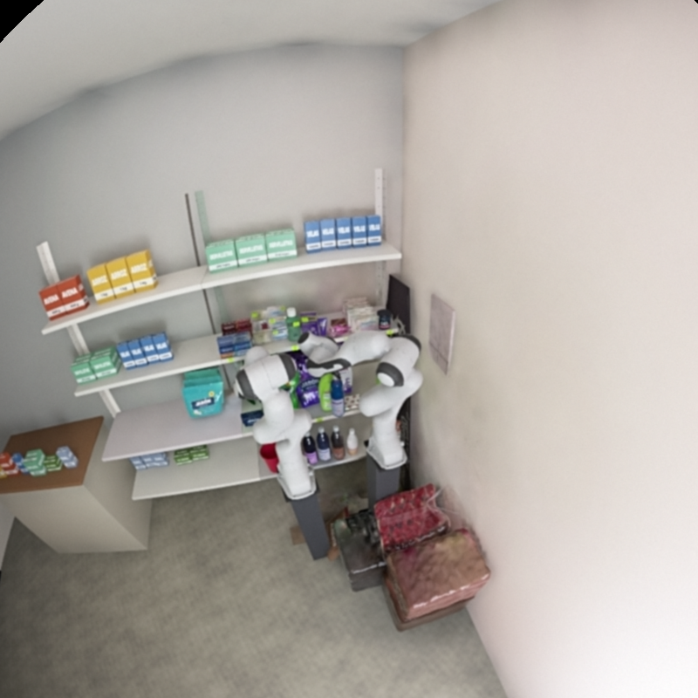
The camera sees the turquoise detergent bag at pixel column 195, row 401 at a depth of 1.89 m.
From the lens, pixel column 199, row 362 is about 1.70 m away.
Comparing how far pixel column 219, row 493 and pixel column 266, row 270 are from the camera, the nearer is pixel column 266, row 270.
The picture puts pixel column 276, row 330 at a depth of 1.82 m.
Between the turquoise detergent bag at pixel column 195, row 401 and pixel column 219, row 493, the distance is 1.10 m.
